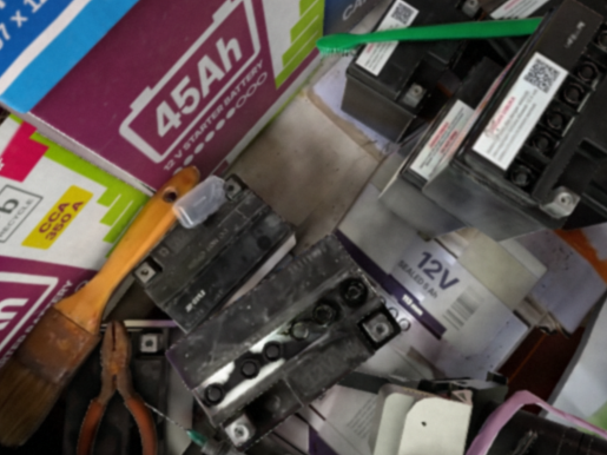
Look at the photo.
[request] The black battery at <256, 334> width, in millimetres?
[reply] 67 millimetres.
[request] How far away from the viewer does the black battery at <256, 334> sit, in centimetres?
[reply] 22.0 centimetres.
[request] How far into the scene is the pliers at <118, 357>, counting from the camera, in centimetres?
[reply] 29.1 centimetres.
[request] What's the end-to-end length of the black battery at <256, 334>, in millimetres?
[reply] 113 millimetres.
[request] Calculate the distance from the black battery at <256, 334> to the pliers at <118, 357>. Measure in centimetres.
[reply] 13.4 centimetres.
